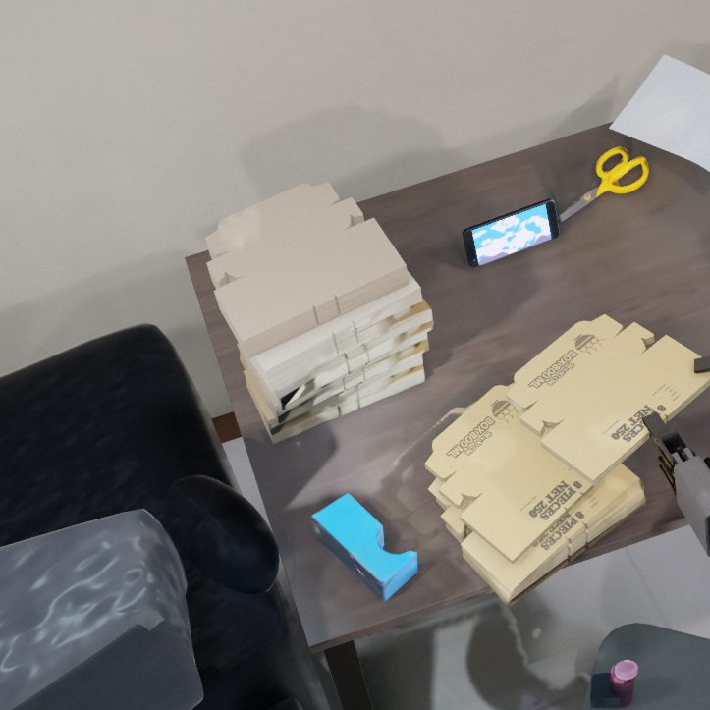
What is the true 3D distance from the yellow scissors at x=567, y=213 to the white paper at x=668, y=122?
about 0.25 m
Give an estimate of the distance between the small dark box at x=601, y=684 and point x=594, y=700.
about 0.03 m
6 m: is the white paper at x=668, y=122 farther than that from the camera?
no
